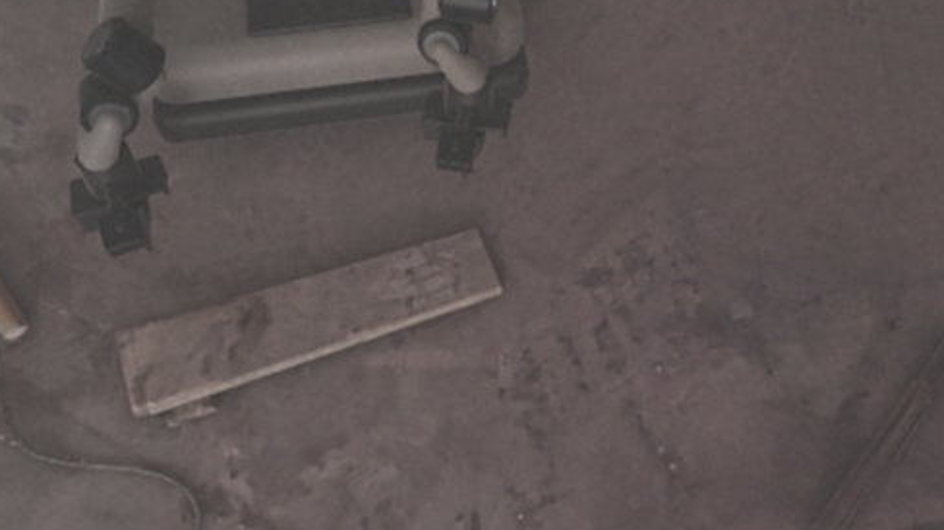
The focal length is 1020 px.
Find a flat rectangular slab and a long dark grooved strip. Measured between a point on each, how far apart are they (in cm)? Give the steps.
Flat rectangular slab: pixel (298, 320), depth ~ 123.2 cm
Long dark grooved strip: pixel (883, 451), depth ~ 118.6 cm
Gap in the image plane ~ 70.7 cm
Depth gap = 123.2 - 118.6 = 4.6 cm
Straight-line distance = sqrt(gap in the image plane**2 + depth gap**2) = sqrt(70.7**2 + 4.6**2) = 70.8 cm
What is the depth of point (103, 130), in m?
1.041
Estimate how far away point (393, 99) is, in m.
1.319
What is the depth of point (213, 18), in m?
1.242
